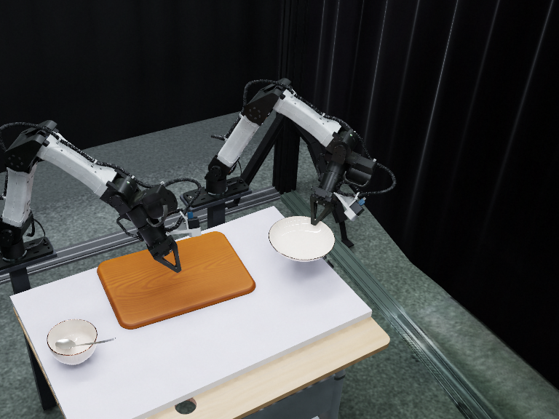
- Estimate the true distance between the white saucer plate located at (290, 236) and the brown wooden tray located at (211, 267).
- Measured in 3D, the distance from the white saucer plate located at (290, 236) to the brown wooden tray located at (211, 267) is 0.8 feet.
- What is the depth value of the spot at (330, 374)?
- The distance between the camera and the spot at (330, 374) comes out to 6.1 feet.
- In the actual world, the spot at (109, 265) is how far from the spot at (127, 198)?
- The distance separating the spot at (109, 265) and the spot at (127, 198) is roughly 1.0 feet.
